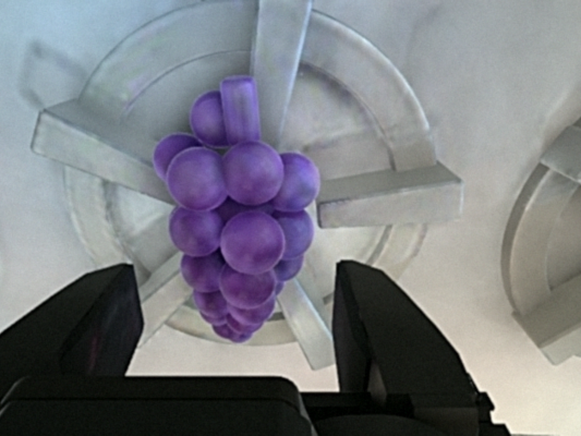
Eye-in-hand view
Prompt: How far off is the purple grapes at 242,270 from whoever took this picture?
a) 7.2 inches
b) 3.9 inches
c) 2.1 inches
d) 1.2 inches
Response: b) 3.9 inches

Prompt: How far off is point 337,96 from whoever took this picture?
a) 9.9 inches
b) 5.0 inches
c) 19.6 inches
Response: b) 5.0 inches

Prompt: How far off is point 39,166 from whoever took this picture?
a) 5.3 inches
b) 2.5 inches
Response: a) 5.3 inches

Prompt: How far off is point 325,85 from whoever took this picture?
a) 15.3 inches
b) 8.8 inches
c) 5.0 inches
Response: c) 5.0 inches

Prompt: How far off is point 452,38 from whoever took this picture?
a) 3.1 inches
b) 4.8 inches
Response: b) 4.8 inches

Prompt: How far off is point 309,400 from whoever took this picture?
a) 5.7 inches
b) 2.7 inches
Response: b) 2.7 inches

